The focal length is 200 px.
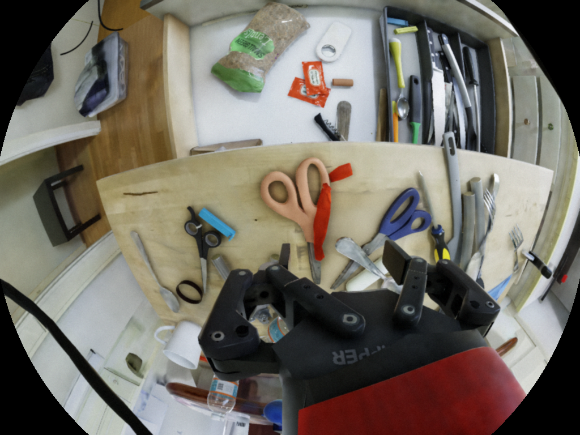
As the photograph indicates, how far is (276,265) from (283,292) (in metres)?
0.022

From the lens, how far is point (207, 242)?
287mm

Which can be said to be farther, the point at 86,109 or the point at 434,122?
the point at 86,109

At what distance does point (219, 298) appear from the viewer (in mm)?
87

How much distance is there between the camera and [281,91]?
14.27 inches

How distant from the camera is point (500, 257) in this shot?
29.9cm

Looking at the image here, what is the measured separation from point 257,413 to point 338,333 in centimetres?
54.1

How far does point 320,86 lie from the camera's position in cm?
34.8

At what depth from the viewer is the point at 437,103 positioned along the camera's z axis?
319 millimetres

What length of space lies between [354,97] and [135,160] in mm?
1448

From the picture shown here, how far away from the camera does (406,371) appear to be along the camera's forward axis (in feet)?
0.097

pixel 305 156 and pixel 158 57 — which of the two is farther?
pixel 158 57

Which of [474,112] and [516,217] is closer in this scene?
[516,217]

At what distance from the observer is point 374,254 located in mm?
294

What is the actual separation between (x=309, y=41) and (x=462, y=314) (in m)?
0.480

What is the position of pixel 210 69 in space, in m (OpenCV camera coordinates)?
(-0.171, -0.320, 0.339)

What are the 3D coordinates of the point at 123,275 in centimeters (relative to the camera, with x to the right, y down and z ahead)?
(-143.0, 49.9, 129.8)
